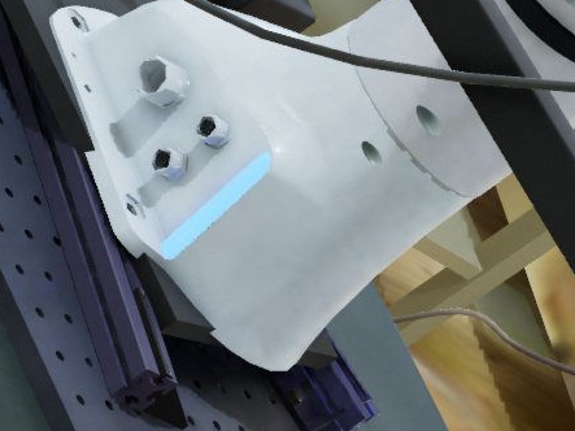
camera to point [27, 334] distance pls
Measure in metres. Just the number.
1.72

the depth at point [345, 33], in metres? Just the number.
1.81

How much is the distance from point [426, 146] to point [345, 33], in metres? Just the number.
0.08

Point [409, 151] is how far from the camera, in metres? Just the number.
1.77

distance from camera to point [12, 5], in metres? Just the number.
1.86

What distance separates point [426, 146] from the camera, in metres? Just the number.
1.77

